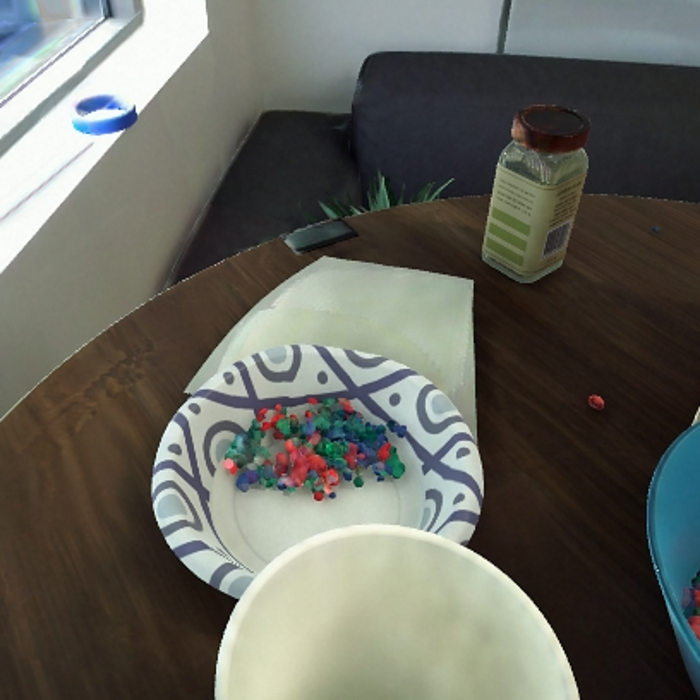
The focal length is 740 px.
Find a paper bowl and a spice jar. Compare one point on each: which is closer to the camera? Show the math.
Paper bowl: pixel (434, 457), depth ≈ 35.4 cm
Spice jar: pixel (532, 199), depth ≈ 45.2 cm
Comparison: 35.4 < 45.2
Closer to the camera: paper bowl
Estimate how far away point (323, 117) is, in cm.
171.9
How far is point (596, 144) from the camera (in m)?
1.406
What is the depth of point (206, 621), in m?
0.312
